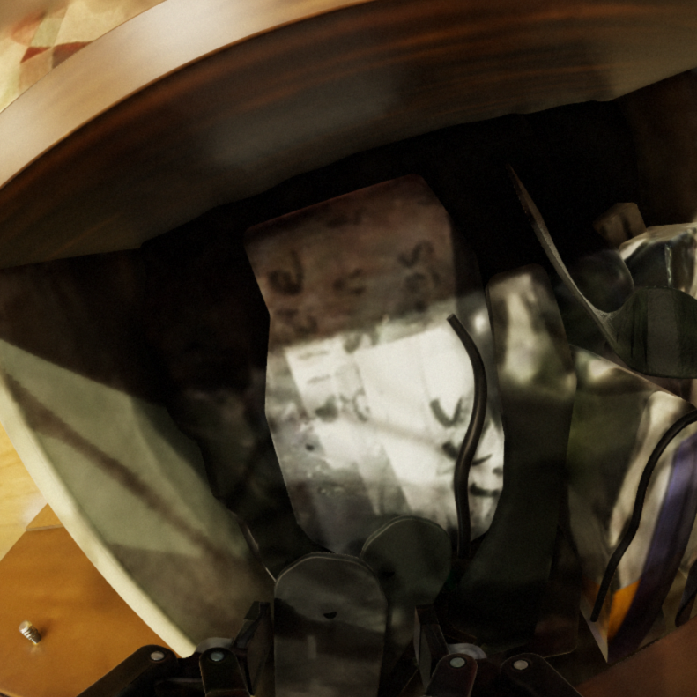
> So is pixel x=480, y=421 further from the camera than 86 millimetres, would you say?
yep
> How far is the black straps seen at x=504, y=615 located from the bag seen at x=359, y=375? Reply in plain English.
Roughly 130 millimetres in a straight line.
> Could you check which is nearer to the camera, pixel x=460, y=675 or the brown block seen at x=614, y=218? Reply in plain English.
Pixel x=460, y=675, I think.
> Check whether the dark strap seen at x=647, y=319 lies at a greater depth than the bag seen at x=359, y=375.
nope
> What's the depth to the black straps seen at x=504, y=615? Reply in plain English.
About 145 millimetres from the camera.
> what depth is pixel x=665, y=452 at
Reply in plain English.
Its depth is about 103 millimetres.
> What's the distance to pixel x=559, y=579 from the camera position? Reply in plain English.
Roughly 155 millimetres from the viewpoint.
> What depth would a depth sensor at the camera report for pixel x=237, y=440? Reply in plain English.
It's roughly 167 millimetres from the lens.
